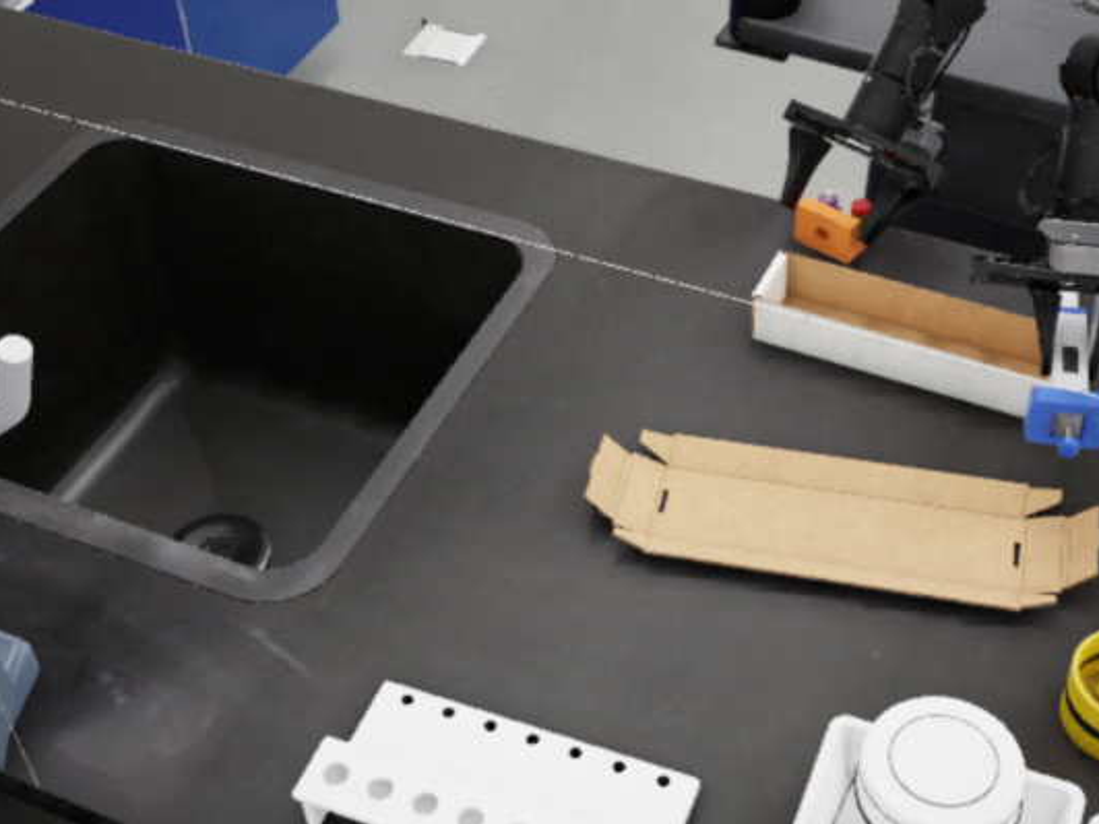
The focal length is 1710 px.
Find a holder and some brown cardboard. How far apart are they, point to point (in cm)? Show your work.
Holder: pixel (841, 236), depth ~ 154.6 cm
Brown cardboard: pixel (856, 498), depth ~ 135.9 cm
Gap in the image plane ~ 22.8 cm
Depth gap = 154.6 - 135.9 = 18.7 cm
Distance = sqrt(gap in the image plane**2 + depth gap**2) = sqrt(22.8**2 + 18.7**2) = 29.5 cm
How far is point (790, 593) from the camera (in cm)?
129.7
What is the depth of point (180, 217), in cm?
179.1
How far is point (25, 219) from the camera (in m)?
1.671
